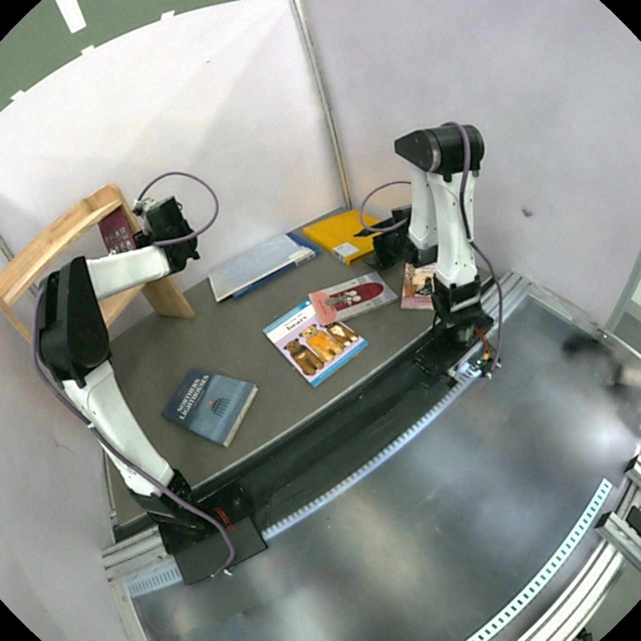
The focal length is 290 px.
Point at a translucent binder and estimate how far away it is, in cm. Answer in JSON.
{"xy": [227, 276], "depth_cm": 95.8}
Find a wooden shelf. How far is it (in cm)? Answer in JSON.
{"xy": [38, 247], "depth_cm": 49.2}
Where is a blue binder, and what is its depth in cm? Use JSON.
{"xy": [276, 274], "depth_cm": 88.6}
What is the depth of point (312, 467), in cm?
46.3
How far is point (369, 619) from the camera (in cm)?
25.9
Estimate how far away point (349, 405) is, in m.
0.536
